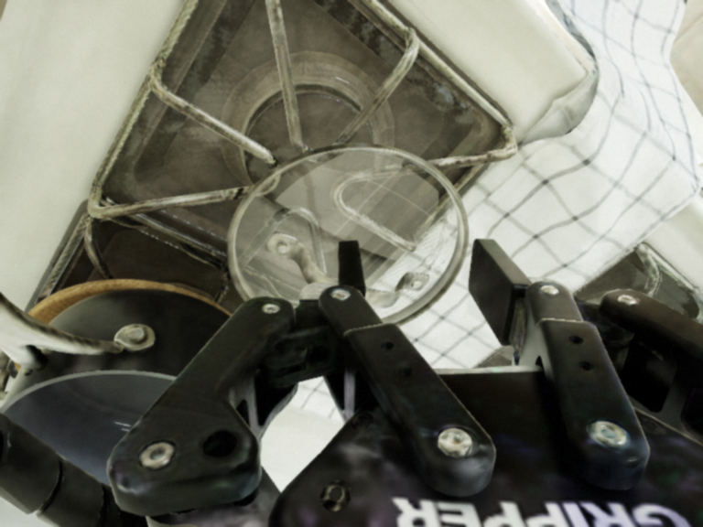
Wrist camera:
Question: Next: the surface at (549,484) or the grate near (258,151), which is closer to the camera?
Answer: The surface at (549,484) is the nearer one.

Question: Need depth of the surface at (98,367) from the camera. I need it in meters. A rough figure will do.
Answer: Around 0.26 m.

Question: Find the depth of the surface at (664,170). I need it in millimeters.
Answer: 355 mm, roughly.

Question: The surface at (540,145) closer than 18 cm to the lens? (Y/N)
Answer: N.

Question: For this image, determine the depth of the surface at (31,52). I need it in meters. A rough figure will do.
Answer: About 0.26 m from the camera.

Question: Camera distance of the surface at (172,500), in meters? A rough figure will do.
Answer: Roughly 0.07 m.

